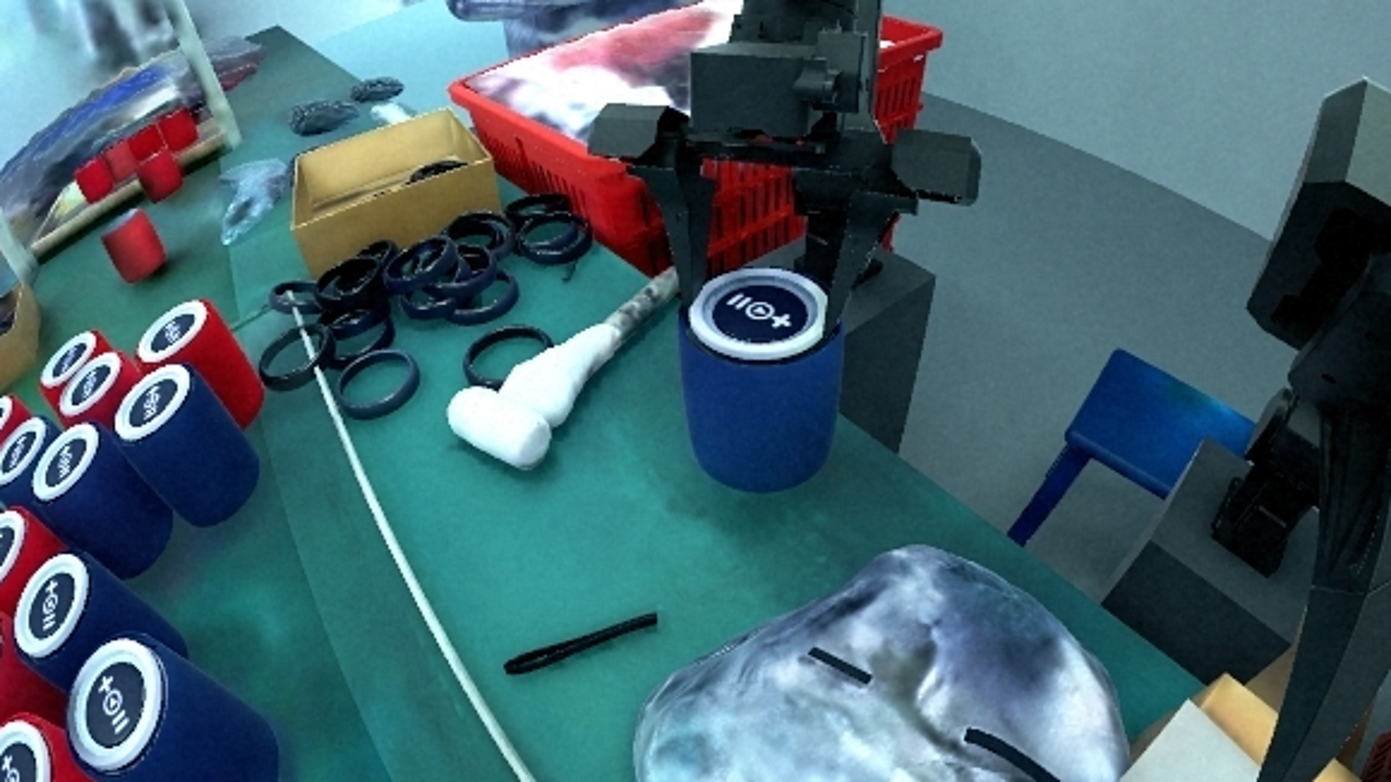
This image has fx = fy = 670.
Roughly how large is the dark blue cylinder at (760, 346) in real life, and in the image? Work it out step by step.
True size ≈ 12.4 cm
Opposite edges: (760, 266), (760, 494)
Size in the image = 494 − 266 = 228 px
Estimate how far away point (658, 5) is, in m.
1.96
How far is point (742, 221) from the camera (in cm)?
84.2
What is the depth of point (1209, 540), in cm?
35.8
